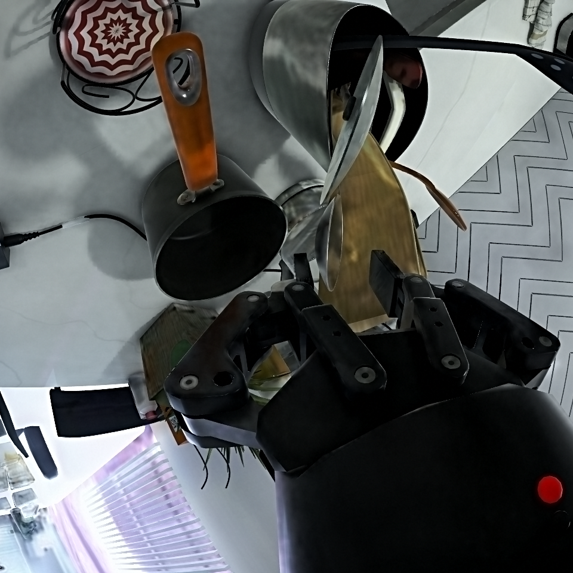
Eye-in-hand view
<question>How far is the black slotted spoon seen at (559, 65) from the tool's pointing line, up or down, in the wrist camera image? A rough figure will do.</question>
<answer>up by 6in</answer>
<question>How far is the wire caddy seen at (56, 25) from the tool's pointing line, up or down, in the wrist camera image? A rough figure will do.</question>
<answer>up by 7in</answer>
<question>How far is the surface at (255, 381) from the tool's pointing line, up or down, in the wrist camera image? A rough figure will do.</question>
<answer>down by 14in</answer>
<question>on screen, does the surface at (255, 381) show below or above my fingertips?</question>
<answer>below</answer>
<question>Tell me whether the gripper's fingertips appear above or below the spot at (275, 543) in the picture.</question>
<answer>above</answer>
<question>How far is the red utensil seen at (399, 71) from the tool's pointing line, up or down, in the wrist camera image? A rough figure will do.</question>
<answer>up by 5in</answer>
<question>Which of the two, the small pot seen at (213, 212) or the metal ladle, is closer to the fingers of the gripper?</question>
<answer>the metal ladle</answer>
